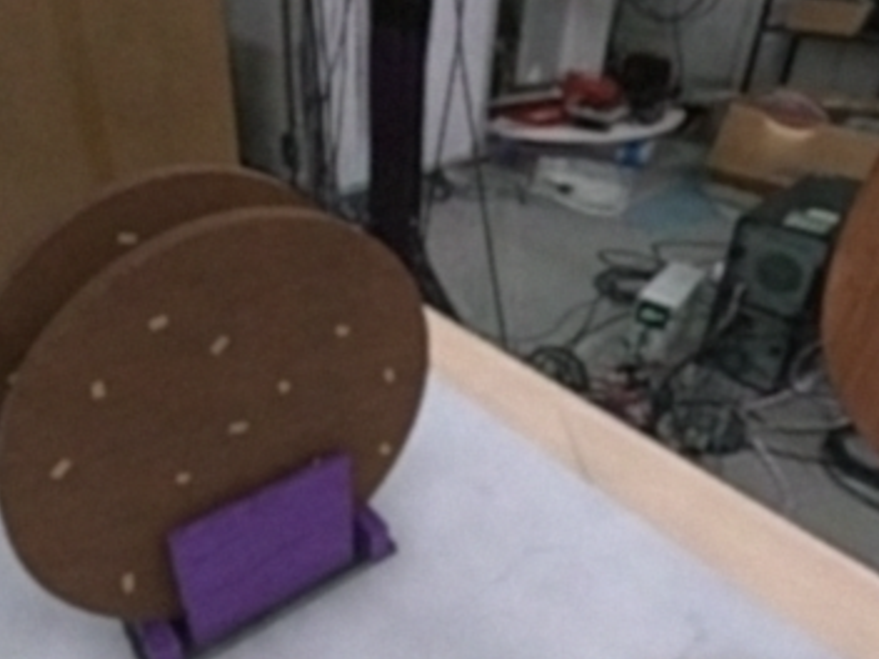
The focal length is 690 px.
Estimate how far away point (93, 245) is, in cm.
24.2
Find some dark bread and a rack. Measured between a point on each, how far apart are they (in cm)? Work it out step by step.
Dark bread: pixel (223, 418), depth ≈ 24.1 cm
Rack: pixel (268, 547), depth ≈ 27.4 cm
Offset across the image ≈ 5.8 cm
Depth offset = 27.4 - 24.1 = 3.3 cm
Distance = √(offset across the image² + depth offset²) = √(5.8² + 3.3²) = 6.7 cm
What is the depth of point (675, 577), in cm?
30.5
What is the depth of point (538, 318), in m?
1.677
